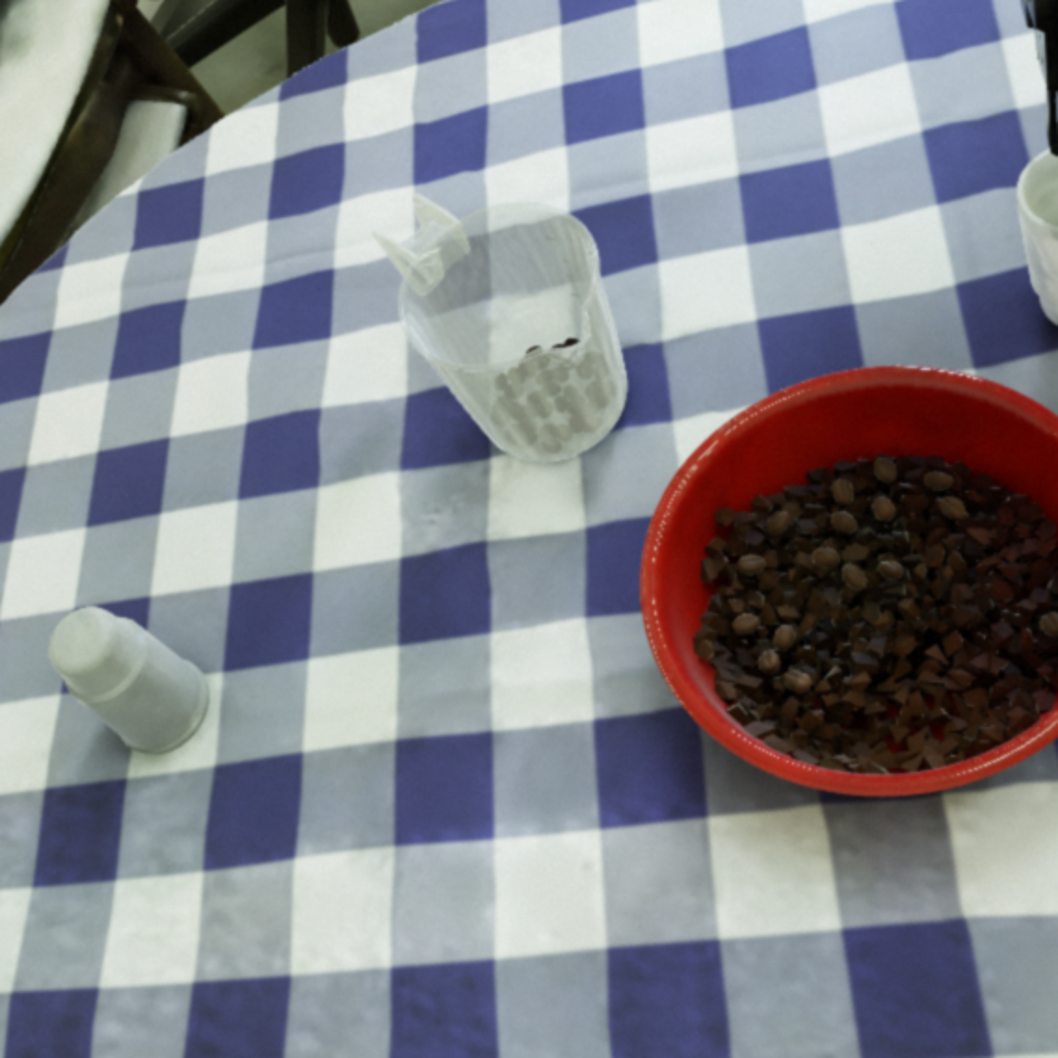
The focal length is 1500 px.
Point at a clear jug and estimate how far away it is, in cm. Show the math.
Pixel: (540, 396)
Opposite edges: (475, 212), (553, 461)
Size in pixels = √((553 − 475)² + (461 − 212)²) = 261 px
Physical size ≈ 10.8 cm
Depth = focal length × physical size / size in pixels = 1500 × 10.8 / 261 = 62.1 cm
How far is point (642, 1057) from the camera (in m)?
0.51
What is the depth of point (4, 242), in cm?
120.7
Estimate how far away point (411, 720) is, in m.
0.60
